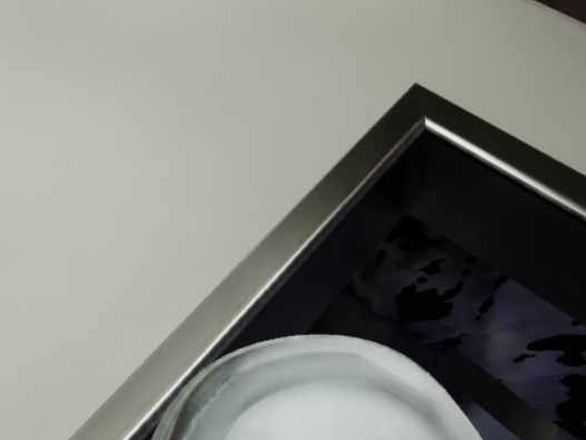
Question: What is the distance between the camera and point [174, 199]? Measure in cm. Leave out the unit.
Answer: 26.8

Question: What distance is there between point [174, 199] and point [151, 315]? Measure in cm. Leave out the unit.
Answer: 5.3

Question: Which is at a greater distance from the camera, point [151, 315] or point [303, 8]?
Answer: point [303, 8]

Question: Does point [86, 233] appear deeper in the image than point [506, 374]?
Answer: no

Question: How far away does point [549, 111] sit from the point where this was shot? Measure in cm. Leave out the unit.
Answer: 28.5

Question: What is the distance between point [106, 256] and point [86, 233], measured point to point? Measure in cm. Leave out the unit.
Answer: 1.5

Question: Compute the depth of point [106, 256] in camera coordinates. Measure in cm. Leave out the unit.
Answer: 25.4

